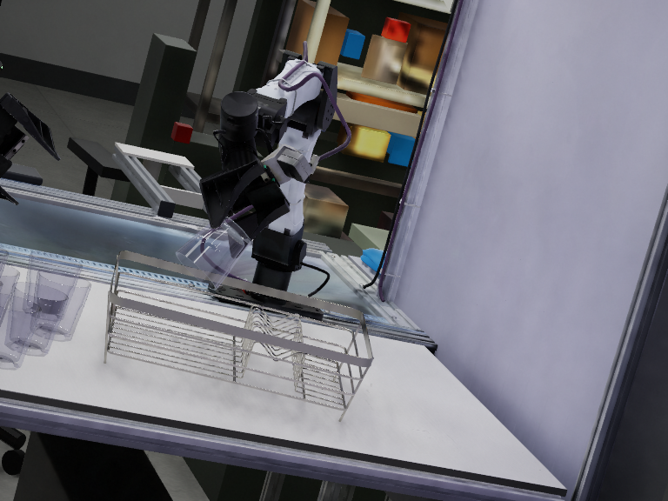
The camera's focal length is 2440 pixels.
(1) Depth to the wire dish rack located at column 264, row 337, please. Measure in centimeters. Tell me briefly.
Solution: It's about 358 centimeters away.
(2) Depth to the spot at pixel column 96, row 456, please. Measure in centimeters. Tell me briefly.
Solution: It's about 430 centimeters away.
(3) Depth to the clear cup located at column 207, row 259, please. Measure in centimeters. Tell me briefly.
Solution: It's about 363 centimeters away.
(4) Depth to the spot at pixel column 440, row 388, please. Measure in centimeters. Tell me briefly.
Solution: It's about 401 centimeters away.
(5) Depth to the spot at pixel column 499, row 370, please. Measure in centimeters. Tell me briefly.
Solution: It's about 404 centimeters away.
